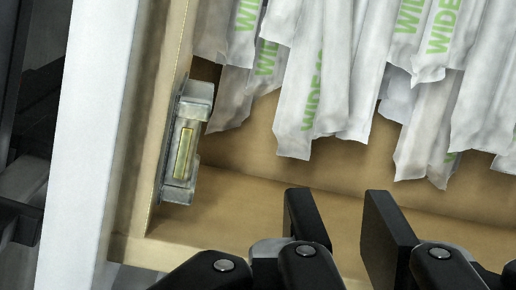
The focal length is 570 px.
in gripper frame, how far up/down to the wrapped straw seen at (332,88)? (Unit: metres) It's 0.025 m up in the gripper's frame.
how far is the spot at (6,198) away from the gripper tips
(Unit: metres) Around 0.138 m to the spot at (6,198).
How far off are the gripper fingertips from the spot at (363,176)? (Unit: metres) 0.121 m away.
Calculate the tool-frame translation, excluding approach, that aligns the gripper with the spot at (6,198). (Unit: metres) You'd move 0.122 m left and 0.019 m down.
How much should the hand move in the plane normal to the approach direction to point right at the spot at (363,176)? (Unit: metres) Shift 0.036 m right and 0.030 m down.
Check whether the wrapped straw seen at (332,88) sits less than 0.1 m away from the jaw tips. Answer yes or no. Yes.
